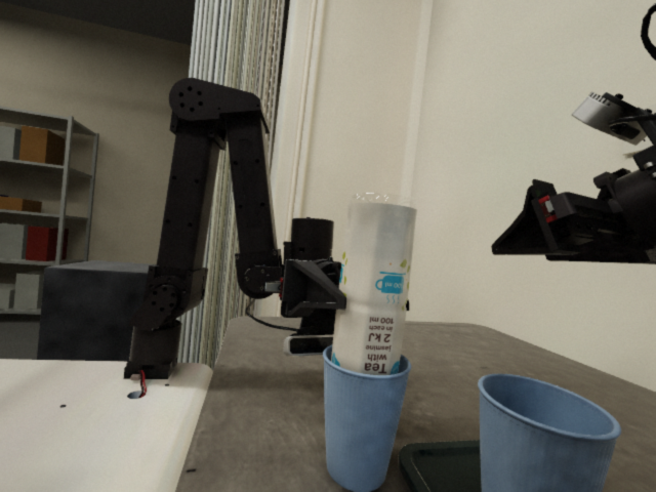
- What distance separates the blue cup located at <373, 403> from the camera, in inches? Use a full sentence.
- Seen from the camera, the blue cup located at <373, 403> lies at a depth of 9.6in.
- What distance separates pixel <479, 244> from the camera, in inches? Use a full sentence.
- Seen from the camera, pixel <479, 244> lies at a depth of 39.6in.
- What distance separates pixel <601, 87> from the camera, in inches? Use a full sentence.
- Seen from the camera, pixel <601, 87> lies at a depth of 27.0in.
- What distance separates pixel <234, 141> from the camera, in inches? Use a full sentence.
- Seen from the camera, pixel <234, 141> lies at a depth of 16.0in.
- What distance separates pixel <525, 86> from the camera, in inches? Use a full sentence.
- Seen from the camera, pixel <525, 86> lies at a depth of 35.1in.
